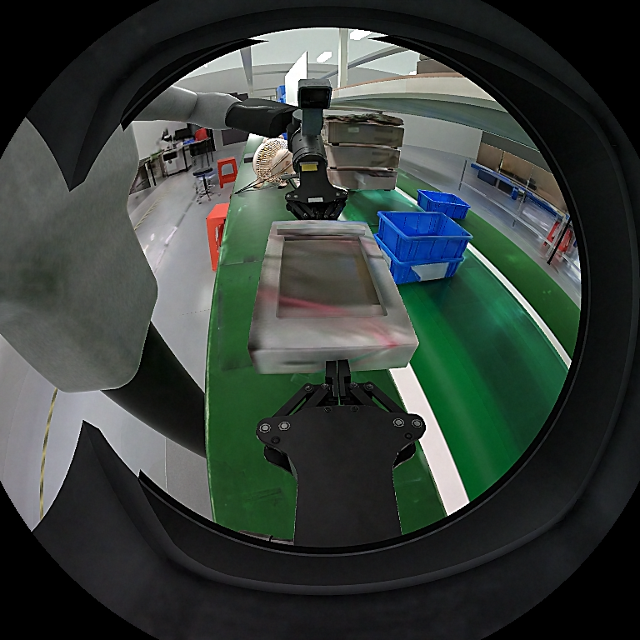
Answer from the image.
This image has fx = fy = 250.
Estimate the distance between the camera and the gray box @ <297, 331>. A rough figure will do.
0.17 m

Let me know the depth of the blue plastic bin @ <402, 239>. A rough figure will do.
0.46 m

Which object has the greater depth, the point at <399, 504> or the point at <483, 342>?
the point at <483, 342>

